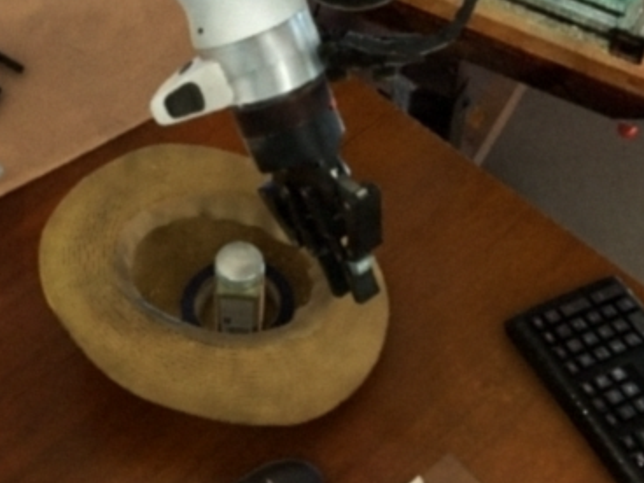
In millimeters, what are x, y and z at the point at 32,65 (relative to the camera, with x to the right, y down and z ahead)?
(-319, -194, 1495)

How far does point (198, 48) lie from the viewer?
958 millimetres

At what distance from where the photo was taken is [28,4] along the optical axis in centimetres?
155.2

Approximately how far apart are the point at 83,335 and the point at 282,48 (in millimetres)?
353

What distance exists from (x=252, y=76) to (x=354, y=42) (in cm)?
7.9

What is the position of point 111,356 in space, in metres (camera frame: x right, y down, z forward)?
(-0.181, 0.099, 1.153)

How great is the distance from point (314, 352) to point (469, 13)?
1.284ft

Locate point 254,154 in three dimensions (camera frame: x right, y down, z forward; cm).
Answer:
(-5.0, -6.4, 98.9)

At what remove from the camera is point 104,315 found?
1162mm

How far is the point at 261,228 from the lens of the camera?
1.292 meters

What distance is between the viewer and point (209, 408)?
3.805 feet

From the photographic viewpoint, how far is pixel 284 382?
3.834 ft

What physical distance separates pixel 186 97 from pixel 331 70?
0.135 m

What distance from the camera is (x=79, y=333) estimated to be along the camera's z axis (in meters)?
1.157

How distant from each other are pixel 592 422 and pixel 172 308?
0.419 meters

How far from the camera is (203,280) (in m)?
1.292

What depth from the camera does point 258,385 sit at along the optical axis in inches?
45.67
